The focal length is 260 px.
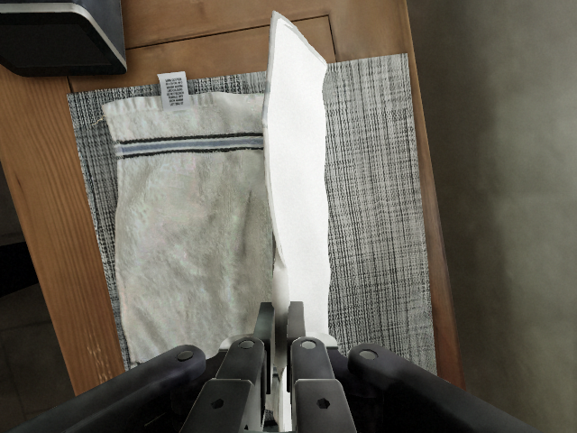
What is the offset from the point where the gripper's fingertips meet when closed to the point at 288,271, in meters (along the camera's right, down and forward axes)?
(0.004, -0.020, 0.022)

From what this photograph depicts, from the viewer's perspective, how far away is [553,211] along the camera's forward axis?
24.5 centimetres

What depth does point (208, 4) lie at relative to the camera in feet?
0.820

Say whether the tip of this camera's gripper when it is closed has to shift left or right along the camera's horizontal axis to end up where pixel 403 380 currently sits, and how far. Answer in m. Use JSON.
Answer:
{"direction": "right", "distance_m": 0.034}

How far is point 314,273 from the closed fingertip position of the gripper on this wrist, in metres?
0.053

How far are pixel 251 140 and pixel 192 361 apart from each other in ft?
0.704

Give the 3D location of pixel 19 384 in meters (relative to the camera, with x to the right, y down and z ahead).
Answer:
(-0.903, 0.564, 0.887)

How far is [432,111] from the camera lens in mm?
385

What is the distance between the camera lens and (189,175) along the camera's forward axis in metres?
0.255

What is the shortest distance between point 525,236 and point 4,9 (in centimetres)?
48.1

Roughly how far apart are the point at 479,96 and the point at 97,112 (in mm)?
402

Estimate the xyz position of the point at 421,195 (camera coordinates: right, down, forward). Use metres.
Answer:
(0.140, -0.022, 0.278)

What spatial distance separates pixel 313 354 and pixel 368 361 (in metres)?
0.016

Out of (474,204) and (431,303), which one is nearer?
(431,303)

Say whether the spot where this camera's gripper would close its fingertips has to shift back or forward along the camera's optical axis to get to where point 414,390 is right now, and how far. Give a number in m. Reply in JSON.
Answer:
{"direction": "back", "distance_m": 0.066}

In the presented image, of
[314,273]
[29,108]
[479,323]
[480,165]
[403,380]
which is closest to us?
[403,380]

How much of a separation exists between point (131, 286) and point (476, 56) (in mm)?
441

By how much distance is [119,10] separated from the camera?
232 mm

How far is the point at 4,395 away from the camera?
34.91 inches

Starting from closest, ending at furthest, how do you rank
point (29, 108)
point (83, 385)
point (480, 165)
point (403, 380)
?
point (403, 380) < point (29, 108) < point (83, 385) < point (480, 165)

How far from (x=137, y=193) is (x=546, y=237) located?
1.285 feet

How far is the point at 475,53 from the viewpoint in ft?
0.965

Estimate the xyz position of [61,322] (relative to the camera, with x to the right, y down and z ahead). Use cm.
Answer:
(-22.8, 10.6, 26.5)

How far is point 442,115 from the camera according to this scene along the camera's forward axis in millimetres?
366

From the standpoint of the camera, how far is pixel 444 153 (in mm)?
377

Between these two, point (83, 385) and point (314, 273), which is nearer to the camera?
point (314, 273)

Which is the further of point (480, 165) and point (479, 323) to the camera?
point (479, 323)
